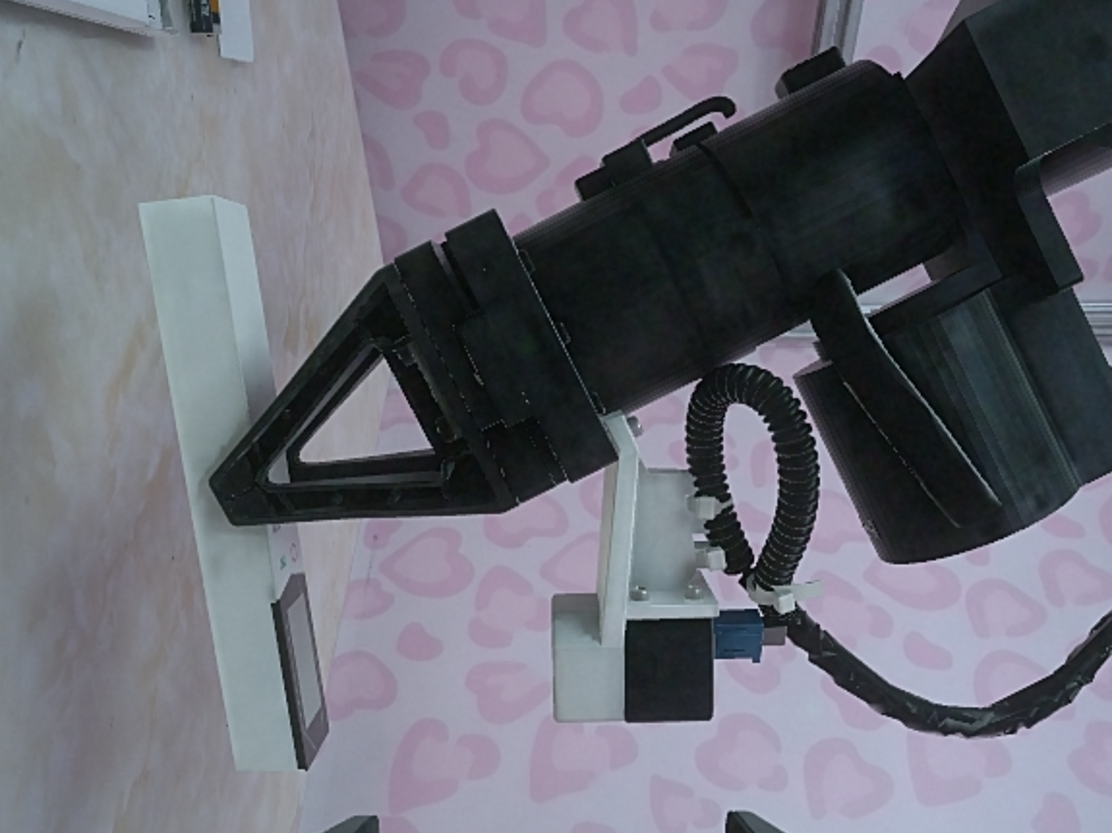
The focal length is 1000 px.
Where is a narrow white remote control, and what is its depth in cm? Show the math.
Location: (248, 573)
Edges: (190, 197), (289, 771)
Size in pixels = √((289 - 190)² + (771 - 197)²) = 582 px
True size ≈ 15.8 cm
Depth = focal length × true size / size in pixels = 1000 × 15.8 / 582 = 27.1 cm
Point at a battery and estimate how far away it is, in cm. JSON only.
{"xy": [194, 0], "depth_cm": 45.0}
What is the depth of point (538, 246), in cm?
25.7
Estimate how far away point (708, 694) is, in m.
0.276
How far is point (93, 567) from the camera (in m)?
0.366
